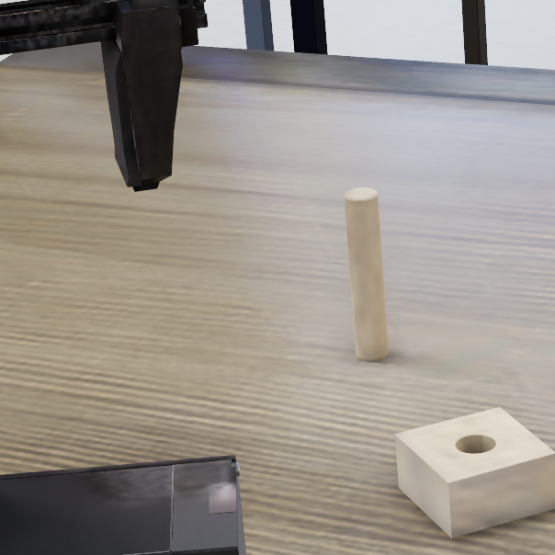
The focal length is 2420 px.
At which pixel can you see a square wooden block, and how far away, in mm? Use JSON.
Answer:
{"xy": [465, 464], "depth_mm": 577}

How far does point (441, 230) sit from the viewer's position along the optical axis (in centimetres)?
75.1

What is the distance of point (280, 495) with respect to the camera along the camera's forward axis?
602 mm

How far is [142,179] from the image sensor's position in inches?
23.18

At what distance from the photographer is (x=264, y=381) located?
0.662 metres

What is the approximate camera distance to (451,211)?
0.764m

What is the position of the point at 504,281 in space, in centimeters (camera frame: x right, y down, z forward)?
(6.6, 0.1, 71.1)

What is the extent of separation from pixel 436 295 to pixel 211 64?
248mm

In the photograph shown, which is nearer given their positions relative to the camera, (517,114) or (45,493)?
(45,493)

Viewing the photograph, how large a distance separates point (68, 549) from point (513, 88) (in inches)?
22.07

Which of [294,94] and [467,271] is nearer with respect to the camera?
[467,271]

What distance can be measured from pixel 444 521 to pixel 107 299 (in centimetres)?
17.9

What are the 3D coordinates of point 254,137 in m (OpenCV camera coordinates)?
(-0.008, -0.049, 0.841)

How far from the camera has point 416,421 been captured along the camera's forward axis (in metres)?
0.633

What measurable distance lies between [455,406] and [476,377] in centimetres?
1.8

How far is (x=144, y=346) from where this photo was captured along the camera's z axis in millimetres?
690

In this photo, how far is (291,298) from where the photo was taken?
712 mm

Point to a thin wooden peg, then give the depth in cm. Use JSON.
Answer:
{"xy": [367, 223], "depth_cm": 65.2}
